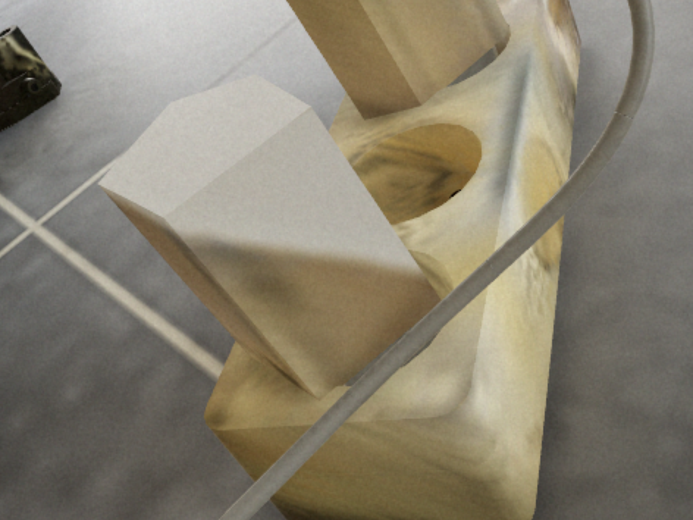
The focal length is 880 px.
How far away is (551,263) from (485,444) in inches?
2.76

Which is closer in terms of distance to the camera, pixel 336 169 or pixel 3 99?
pixel 336 169

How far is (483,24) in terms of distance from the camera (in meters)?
0.237

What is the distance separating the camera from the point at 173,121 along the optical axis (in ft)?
0.555

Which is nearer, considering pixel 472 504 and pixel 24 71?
pixel 472 504

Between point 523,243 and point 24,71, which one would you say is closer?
point 523,243

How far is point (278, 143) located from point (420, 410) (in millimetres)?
53

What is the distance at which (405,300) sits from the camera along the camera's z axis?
0.172 meters

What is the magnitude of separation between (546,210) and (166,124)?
0.074 metres

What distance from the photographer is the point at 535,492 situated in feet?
0.595

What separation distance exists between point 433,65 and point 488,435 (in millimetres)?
107

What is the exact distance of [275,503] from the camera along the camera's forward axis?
19.3cm

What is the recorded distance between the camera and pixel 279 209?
0.153 m

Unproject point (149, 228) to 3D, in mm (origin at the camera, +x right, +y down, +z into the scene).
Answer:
(-36, -6, 160)

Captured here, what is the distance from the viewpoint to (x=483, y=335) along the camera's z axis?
0.166 m

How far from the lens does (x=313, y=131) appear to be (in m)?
0.152

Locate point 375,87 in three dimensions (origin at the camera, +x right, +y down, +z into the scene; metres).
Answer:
(0.007, -0.045, 0.230)
